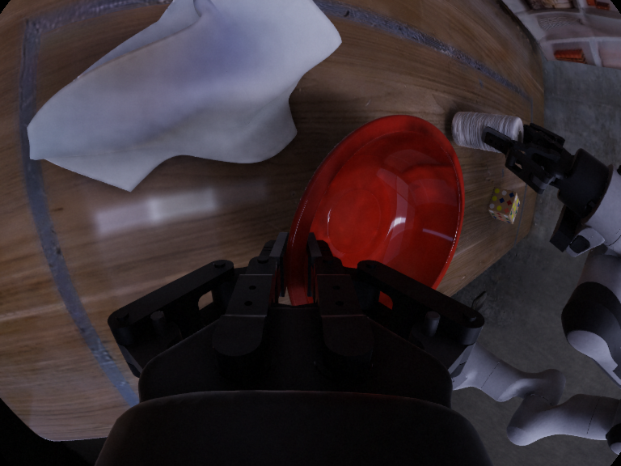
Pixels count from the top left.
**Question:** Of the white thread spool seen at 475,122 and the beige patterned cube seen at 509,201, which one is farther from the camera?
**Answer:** the beige patterned cube

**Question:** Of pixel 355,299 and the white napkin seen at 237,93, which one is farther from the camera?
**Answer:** the white napkin seen at 237,93

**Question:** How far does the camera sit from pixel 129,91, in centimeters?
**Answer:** approx. 9 centimeters

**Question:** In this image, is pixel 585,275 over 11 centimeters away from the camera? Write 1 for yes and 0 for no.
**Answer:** 1

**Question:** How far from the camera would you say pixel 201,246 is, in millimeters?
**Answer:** approx. 215 millimeters

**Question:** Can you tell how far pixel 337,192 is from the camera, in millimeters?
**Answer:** approx. 190 millimeters

